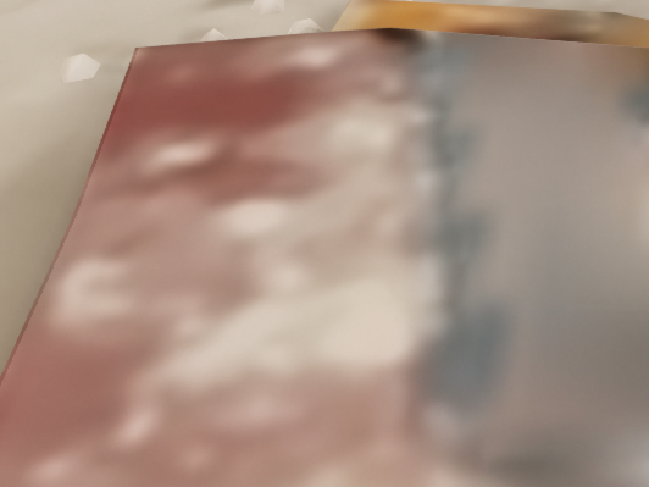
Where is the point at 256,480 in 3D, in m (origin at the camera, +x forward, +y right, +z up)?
(0.204, -0.008, -0.026)

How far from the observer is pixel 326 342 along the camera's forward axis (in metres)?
0.223

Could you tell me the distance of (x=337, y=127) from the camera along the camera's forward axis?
0.866 ft

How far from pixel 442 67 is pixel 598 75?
24 millimetres

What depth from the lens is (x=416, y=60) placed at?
278 mm

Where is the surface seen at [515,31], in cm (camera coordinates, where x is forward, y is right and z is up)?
(29.4, 3.1, 3.5)

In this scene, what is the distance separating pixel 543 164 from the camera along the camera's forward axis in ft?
0.822

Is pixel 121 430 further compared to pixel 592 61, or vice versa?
pixel 592 61

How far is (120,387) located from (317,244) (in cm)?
3.5

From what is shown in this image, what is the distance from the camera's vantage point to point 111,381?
22.2 cm

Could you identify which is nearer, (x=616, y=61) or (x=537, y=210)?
(x=537, y=210)

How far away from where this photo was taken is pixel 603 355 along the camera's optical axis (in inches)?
8.51

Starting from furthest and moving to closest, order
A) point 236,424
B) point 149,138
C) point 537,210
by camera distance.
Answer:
point 149,138 > point 537,210 > point 236,424

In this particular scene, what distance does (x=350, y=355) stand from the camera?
0.221 m

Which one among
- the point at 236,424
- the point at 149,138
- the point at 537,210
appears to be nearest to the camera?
the point at 236,424

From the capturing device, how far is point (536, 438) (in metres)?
0.205

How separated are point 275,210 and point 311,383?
38 mm

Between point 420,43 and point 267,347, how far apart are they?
76 millimetres

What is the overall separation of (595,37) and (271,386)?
10.1 cm

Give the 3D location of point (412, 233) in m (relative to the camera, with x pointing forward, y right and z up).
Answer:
(0.240, 0.012, 0.001)

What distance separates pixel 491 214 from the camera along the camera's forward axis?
24.2 centimetres

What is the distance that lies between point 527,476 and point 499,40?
0.098 metres

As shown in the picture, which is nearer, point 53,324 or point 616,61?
point 53,324
